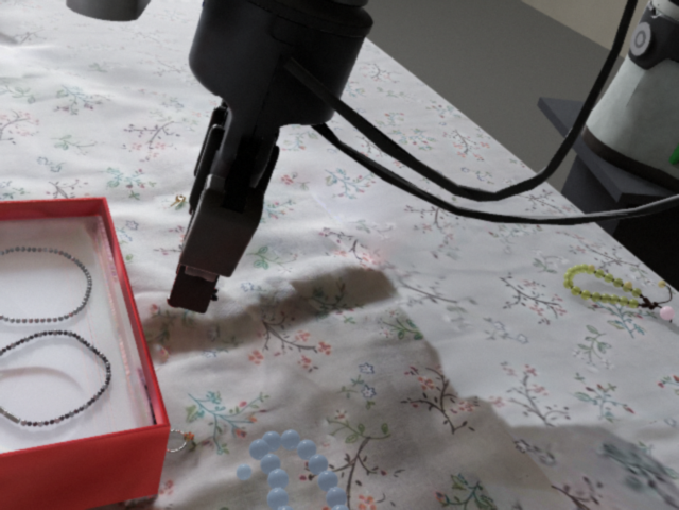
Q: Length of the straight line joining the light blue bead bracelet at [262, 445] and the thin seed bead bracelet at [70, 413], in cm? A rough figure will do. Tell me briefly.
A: Approximately 10cm.
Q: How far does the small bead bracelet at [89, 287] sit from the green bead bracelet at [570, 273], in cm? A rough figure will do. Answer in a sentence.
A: It's about 37cm.
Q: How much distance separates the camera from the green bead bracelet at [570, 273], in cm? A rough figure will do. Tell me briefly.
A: Looks like 58cm.
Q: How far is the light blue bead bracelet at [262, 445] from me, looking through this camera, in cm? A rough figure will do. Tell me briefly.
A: Somewhere near 40cm.
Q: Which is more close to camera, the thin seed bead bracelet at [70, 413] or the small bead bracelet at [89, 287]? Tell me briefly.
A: the thin seed bead bracelet
